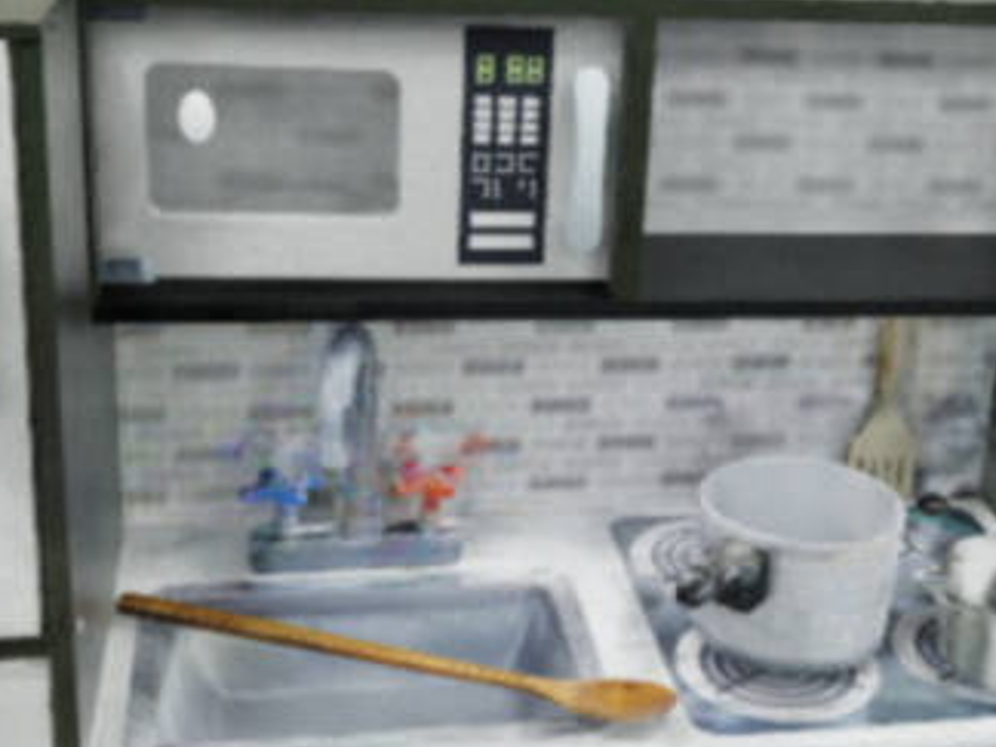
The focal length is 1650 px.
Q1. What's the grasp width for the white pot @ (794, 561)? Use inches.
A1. Close to 4.6 inches.

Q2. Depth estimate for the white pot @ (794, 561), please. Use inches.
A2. Roughly 35.8 inches from the viewpoint.

